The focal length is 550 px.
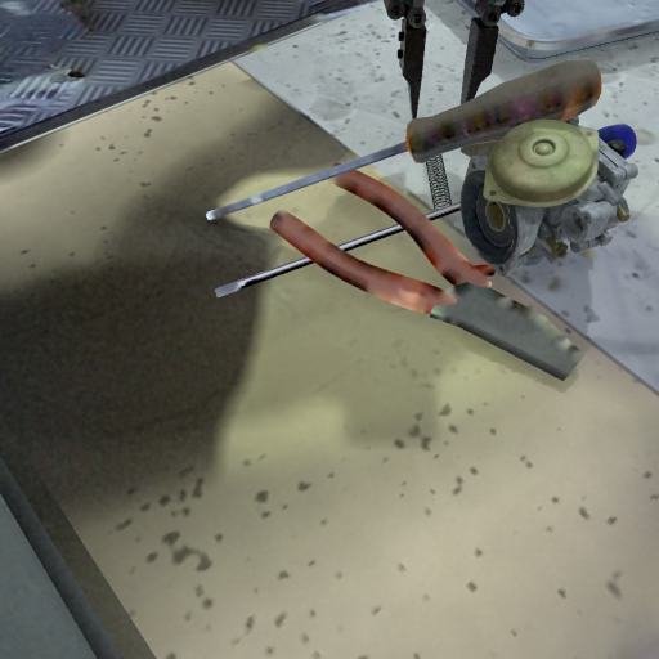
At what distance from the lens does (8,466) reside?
0.573ft

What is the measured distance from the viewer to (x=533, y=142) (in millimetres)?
269

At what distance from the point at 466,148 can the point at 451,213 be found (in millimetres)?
46

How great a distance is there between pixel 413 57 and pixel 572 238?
146 millimetres

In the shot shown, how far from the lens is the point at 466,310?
0.30 m

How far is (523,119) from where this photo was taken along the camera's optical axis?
28.4cm

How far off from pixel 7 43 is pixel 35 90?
0.285ft

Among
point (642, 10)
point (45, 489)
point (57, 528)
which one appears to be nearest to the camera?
point (57, 528)

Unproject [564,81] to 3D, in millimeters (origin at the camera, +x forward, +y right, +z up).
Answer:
(273, 116, 122)

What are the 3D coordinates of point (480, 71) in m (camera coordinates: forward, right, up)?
(0.337, 0.092, 0.157)

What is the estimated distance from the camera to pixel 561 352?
28.8 cm

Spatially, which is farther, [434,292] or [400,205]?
[400,205]

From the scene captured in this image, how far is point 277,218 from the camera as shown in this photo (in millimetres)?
328

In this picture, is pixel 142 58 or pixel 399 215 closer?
pixel 399 215

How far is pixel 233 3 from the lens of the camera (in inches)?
20.64

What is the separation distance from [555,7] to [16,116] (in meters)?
0.48

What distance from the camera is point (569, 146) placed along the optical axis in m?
0.27
